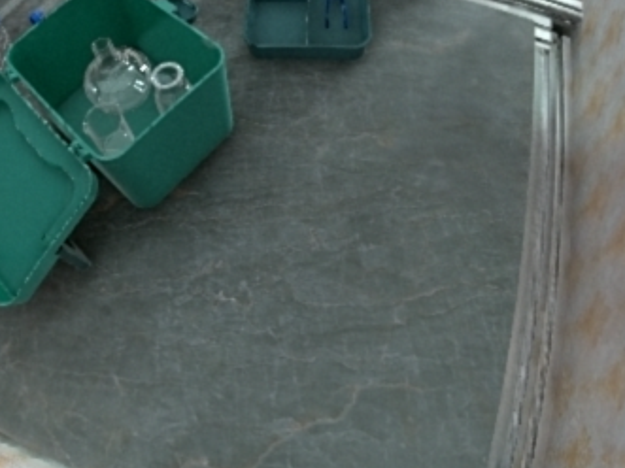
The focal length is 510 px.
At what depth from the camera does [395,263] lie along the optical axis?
50.5cm

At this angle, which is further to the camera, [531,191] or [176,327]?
[531,191]

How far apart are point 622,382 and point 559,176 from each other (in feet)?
1.04

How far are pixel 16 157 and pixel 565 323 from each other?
24.56 inches

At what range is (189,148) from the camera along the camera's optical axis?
0.49 meters

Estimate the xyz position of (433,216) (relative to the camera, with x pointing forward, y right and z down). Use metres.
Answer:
(0.523, 0.127, -0.018)

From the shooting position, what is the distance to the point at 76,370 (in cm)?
46.2

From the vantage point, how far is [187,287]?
0.49 m

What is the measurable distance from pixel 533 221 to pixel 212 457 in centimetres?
42.0

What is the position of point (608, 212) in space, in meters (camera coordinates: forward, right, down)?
(0.477, 0.317, -0.019)

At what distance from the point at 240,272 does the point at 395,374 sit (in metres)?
0.18

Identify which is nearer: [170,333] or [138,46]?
[170,333]

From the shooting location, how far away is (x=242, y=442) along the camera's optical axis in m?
0.44

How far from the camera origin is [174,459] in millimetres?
436

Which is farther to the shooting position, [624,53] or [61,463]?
[624,53]

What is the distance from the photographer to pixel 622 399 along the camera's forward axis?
366 millimetres

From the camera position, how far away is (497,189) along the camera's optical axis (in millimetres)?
534
